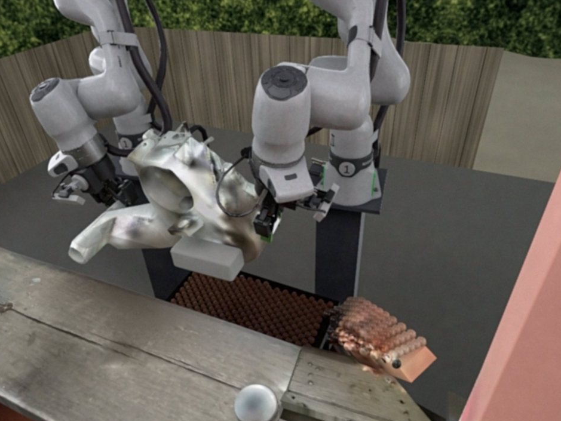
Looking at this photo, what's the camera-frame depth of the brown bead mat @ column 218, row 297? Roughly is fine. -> I'd say 1.32 meters.
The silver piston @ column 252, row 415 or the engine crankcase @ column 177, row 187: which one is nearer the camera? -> The silver piston.
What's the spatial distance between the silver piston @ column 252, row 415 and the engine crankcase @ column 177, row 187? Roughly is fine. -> Roughly 0.49 meters.
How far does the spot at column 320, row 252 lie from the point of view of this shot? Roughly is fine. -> Roughly 1.37 meters.
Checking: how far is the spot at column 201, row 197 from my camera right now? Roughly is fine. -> 0.82 meters.
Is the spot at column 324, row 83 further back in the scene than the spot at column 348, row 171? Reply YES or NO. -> NO
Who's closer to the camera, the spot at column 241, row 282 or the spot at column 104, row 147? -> That's the spot at column 104, row 147.
